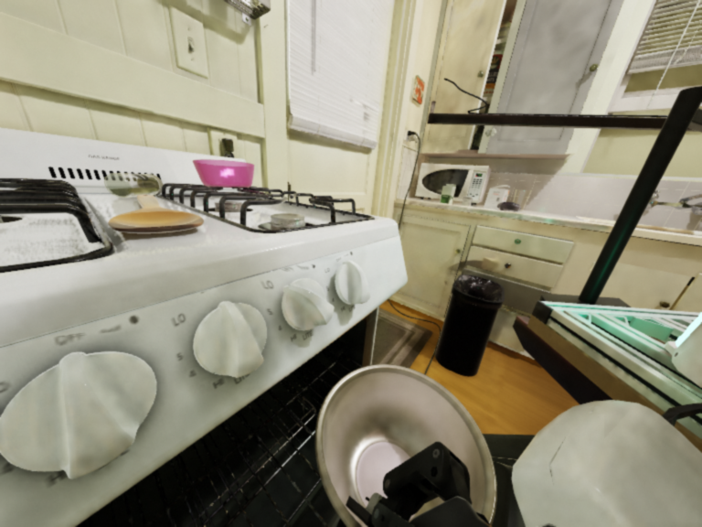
Need the farther of the surface at x=563, y=391 and the knob located at x=52, y=426 from the camera.
Answer: surface at x=563, y=391
I need to know: is the waste bin located at x=466, y=354 nearer the camera than the wooden spoon located at x=155, y=222 is?
Answer: No
Which one's further back, the stove grate located at x=51, y=198 or the surface at x=690, y=244?
Answer: surface at x=690, y=244
Which is further into the scene, the surface at x=452, y=91 or the surface at x=73, y=456?
Answer: surface at x=452, y=91
Tell me how far into the scene the surface at x=485, y=337 sits, measured from the camera. Measure in centimetres. Digits only.
Answer: 116.5
How far does the camera sit from the surface at x=417, y=64, in centimetres? Digits only.
Answer: 138.5
How far back from the lens is the surface at x=356, y=115, in centimetres? Digits only.
Answer: 120.2
What distance is there between the stove grate located at x=51, y=198 and the wooden spoon located at x=155, y=222, in centimetres? Digits only.
Answer: 7.0
